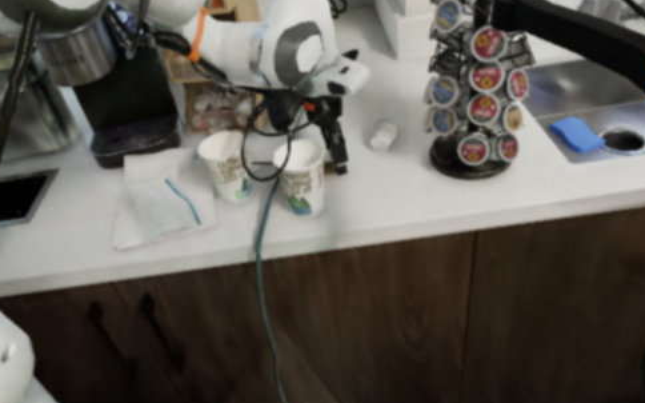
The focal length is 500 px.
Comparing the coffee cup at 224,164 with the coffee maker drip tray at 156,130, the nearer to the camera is the coffee cup.
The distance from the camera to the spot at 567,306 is 40 inches.
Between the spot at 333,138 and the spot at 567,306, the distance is 23 inches.
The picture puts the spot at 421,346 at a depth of 43 inches.
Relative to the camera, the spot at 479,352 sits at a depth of 44 inches.
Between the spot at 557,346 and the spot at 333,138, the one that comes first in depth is the spot at 333,138.
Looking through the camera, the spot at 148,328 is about 39 inches away.
